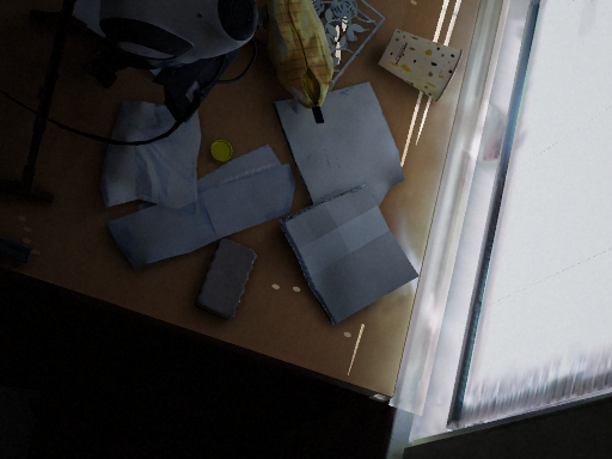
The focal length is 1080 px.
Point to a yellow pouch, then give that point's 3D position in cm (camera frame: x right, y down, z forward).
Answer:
[308, 60], at (0.4, -24.8, 158.6)

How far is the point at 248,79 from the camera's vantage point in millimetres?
1618

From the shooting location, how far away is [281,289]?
1.54 metres

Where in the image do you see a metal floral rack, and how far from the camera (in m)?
(335, 2), 1.660 m

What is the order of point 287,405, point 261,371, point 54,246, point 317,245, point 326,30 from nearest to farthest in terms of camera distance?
1. point 54,246
2. point 317,245
3. point 326,30
4. point 287,405
5. point 261,371

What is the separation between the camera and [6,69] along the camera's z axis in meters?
1.50

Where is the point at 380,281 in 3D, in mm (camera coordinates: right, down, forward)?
(109, 76, 1575)

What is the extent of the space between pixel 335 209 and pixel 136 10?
47.3 centimetres

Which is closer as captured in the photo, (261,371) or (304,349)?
(304,349)

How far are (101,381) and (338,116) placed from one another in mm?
840

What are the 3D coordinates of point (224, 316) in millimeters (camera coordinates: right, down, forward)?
(-112, 119, 1483)

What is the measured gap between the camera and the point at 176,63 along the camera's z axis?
53.73 inches

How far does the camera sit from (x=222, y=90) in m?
1.60

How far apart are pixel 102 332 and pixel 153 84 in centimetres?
77.3

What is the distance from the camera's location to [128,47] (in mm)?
1267

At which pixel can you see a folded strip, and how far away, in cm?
[165, 224], 149.5 cm

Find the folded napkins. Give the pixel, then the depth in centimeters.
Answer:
(332, 255), 155.9 centimeters

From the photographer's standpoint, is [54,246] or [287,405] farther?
[287,405]

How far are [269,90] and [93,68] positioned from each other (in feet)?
0.94

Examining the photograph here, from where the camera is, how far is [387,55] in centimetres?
165.1

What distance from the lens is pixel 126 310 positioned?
4.815ft
